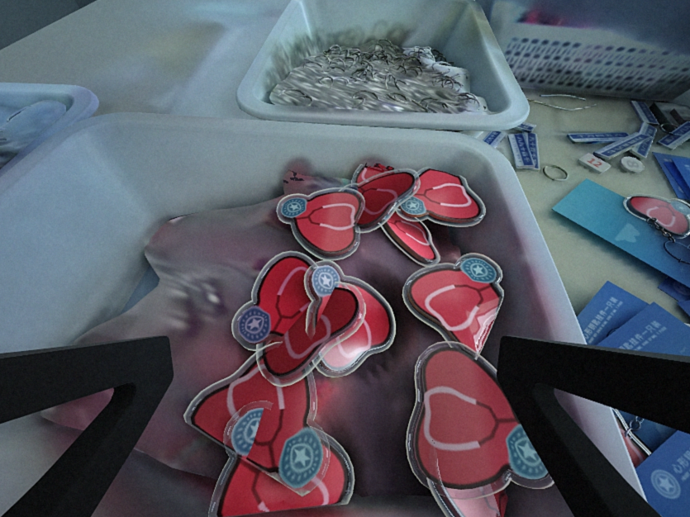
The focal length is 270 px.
Query: What is the depth value of the loose red heart near x=256, y=322? (Unit: millimetres)
Result: 131 mm
Query: If you measured from the camera, would pixel x=417, y=121 or pixel x=228, y=317 be closer?
Result: Pixel x=228, y=317
Query: what's the real distance the loose red heart near x=256, y=322 to pixel x=540, y=497
(Unit: millimetres)
Result: 134 mm
Query: From the camera, how far is pixel x=182, y=85? (Unit: millimetres)
Result: 421 mm
Query: Which is nearer to the camera, would you say: pixel x=37, y=113 or pixel x=164, y=429?
Result: Pixel x=164, y=429
